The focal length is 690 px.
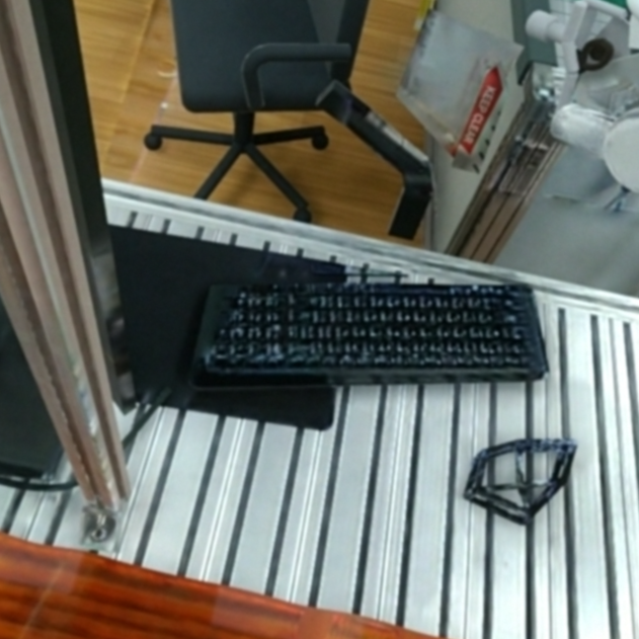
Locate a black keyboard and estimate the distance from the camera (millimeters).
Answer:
(320, 328), 746 millimeters

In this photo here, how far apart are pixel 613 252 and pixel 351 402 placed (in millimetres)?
851

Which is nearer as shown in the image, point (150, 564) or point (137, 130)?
point (150, 564)

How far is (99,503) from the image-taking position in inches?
24.66

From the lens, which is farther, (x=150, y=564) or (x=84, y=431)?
(x=150, y=564)

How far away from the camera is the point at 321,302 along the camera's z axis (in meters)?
0.766

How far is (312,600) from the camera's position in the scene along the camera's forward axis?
0.638m

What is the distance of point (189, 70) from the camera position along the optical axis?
1.381 metres

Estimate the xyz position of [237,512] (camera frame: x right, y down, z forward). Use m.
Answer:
(-0.078, 0.184, 0.666)

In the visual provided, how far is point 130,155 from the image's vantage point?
5.981ft

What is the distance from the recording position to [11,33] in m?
0.209

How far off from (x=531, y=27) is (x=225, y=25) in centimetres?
89.9

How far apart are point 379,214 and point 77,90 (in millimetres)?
1562

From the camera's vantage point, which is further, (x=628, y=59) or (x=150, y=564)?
(x=628, y=59)

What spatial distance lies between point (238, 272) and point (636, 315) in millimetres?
482

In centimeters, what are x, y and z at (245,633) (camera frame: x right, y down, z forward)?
(-6.4, 26.9, 60.2)

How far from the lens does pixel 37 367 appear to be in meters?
0.380

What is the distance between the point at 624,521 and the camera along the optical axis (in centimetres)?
71.3
